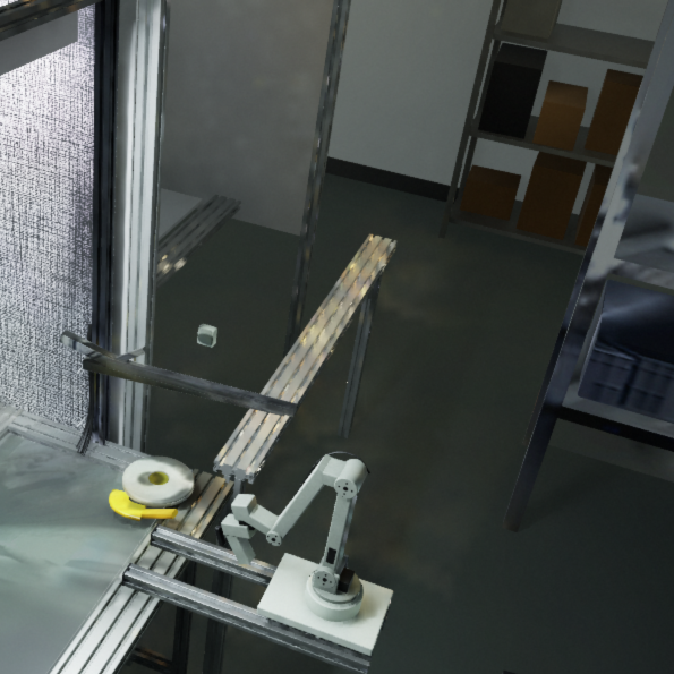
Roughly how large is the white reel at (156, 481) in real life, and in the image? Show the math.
Real size ≈ 14.1 cm
Edges: (122, 481), (194, 481)
Size in the image = 194 − 122 = 72 px
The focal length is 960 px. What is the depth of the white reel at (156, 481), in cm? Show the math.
Distance = focal length × real size / size in the image = 960 × 14.1 / 72 = 188.0 cm
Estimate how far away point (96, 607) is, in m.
1.650
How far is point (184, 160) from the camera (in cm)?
309.1
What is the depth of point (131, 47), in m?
1.601
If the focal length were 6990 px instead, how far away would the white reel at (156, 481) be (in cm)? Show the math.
Distance = focal length × real size / size in the image = 6990 × 14.1 / 72 = 1368.9 cm
